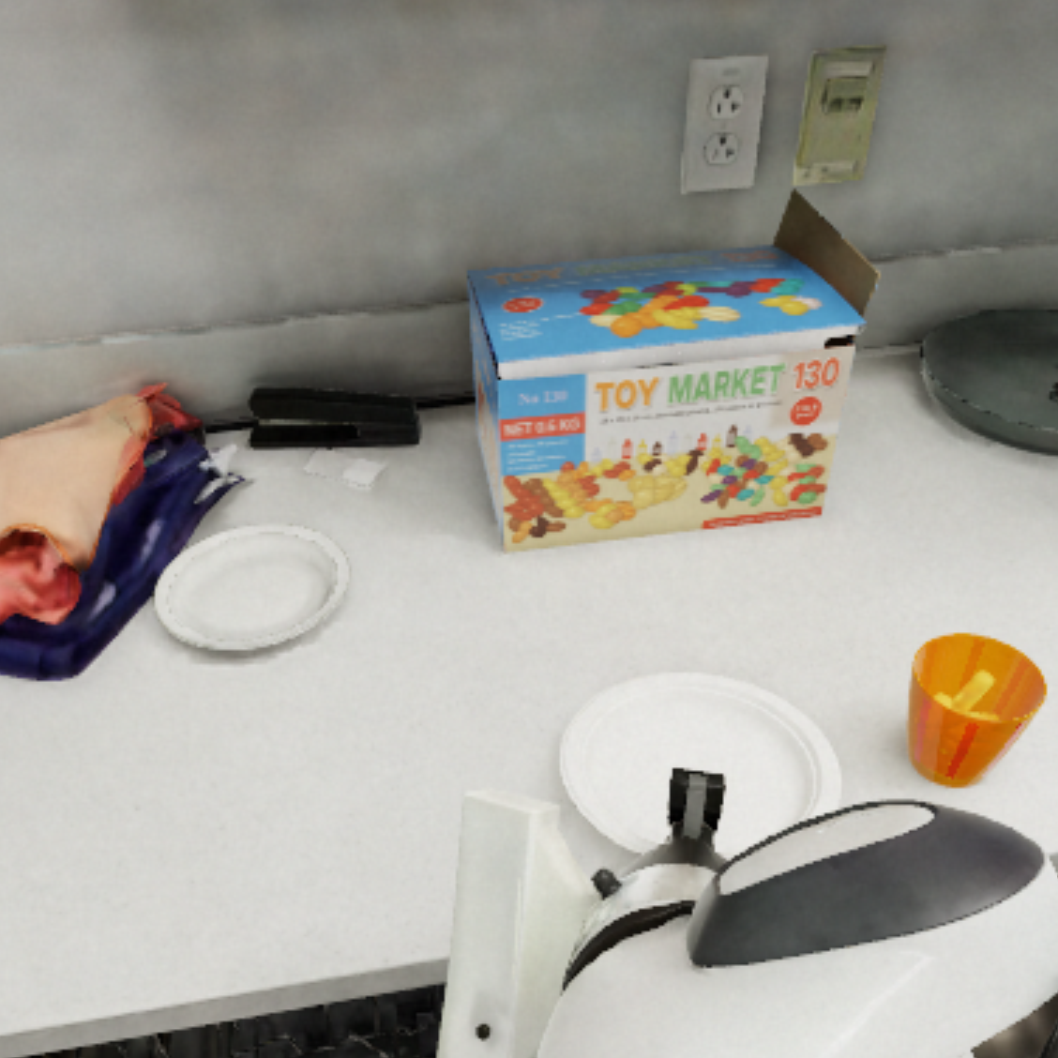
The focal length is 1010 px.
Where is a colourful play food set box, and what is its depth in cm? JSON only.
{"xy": [575, 367], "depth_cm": 74.7}
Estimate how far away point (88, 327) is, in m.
0.943
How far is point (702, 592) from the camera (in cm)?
80.8
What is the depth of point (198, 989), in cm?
56.7
